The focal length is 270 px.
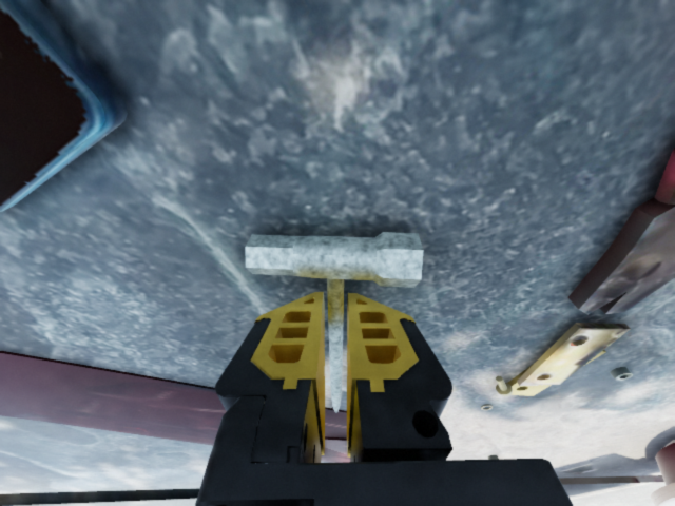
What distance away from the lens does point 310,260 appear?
0.103 metres

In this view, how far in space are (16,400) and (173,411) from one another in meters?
0.122

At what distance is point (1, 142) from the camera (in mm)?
89

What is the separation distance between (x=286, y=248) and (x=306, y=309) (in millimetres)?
27

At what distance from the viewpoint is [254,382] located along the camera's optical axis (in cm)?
7.2

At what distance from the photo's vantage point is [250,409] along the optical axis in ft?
0.207

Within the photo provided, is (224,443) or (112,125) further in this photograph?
(112,125)

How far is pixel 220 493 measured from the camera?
0.050 metres

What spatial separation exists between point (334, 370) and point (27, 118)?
165 millimetres

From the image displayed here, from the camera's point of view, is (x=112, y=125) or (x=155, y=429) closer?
(x=112, y=125)

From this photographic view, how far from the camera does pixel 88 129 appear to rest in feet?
0.284

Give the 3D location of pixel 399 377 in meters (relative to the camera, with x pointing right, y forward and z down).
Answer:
(0.017, 0.073, 0.034)

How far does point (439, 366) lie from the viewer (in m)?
0.078

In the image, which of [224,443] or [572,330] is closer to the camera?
[224,443]

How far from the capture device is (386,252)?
0.100m

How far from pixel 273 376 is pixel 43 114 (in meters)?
0.108

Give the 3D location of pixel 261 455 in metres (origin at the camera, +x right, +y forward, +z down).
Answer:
(-0.016, 0.055, 0.041)

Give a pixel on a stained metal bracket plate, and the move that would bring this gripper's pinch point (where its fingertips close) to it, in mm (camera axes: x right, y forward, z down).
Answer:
[587,343], offset (150, 23, 28)
